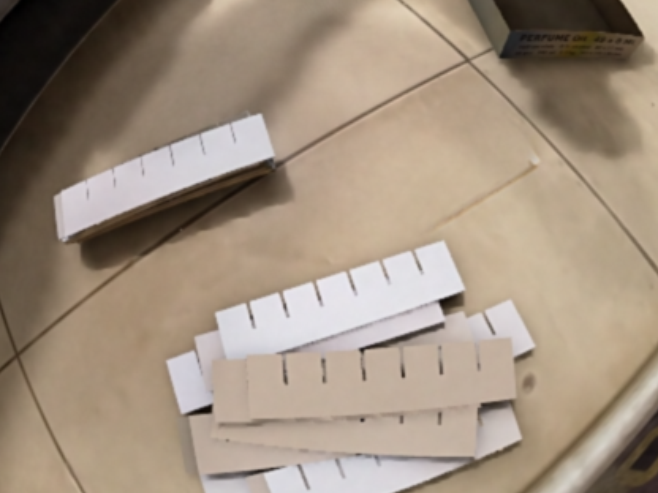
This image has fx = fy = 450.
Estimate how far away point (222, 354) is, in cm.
23.9
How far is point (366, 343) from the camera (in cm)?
24.8
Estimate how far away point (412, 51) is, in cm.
33.5
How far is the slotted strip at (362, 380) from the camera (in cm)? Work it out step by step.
Actual span ≈ 14.2 cm
Endpoints: (248, 388), (513, 370)
Span in the image = √((513 − 248)² + (388 − 370)²) = 266 px
Depth = focal length × actual span ÷ span in the image = 450 × 14.2 ÷ 266 = 24.0 cm
